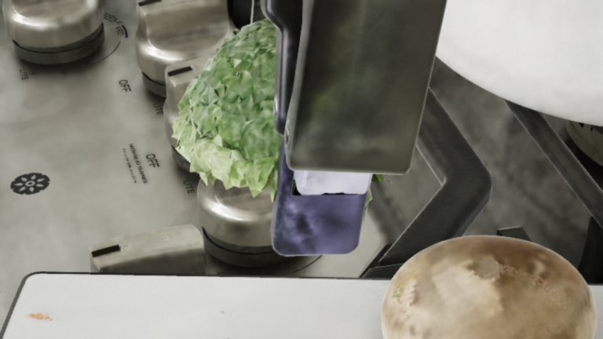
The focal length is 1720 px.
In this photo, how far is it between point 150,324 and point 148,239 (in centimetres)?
5.3

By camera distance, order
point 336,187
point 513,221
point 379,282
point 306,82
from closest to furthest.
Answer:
point 306,82 < point 336,187 < point 379,282 < point 513,221

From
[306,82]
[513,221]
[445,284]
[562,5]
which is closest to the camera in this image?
[306,82]

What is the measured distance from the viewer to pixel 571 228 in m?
0.703

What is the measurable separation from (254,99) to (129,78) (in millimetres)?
317

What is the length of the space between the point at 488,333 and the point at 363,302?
0.225 feet

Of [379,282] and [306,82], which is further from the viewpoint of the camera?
[379,282]

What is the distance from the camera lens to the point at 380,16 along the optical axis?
1.131 ft

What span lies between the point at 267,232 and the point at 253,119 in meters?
0.188

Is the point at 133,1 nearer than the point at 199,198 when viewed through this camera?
No

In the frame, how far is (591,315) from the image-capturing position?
1.581ft

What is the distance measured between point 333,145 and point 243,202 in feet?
0.801

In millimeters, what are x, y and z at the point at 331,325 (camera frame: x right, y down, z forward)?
(9, 47, 522)

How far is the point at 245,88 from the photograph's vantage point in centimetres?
42.8

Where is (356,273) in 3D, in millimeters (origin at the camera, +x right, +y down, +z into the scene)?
(20, 37, 612)

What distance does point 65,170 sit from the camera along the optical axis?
0.678 metres

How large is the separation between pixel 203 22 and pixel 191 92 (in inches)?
10.73

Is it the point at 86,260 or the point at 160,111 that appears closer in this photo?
the point at 86,260

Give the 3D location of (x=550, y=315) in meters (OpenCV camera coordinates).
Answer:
(0.068, 0.040, 0.473)

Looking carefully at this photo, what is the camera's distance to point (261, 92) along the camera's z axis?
425 mm

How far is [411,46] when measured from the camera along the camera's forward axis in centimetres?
35.1

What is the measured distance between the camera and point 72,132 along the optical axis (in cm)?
70.2

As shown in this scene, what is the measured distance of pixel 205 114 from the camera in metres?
0.433
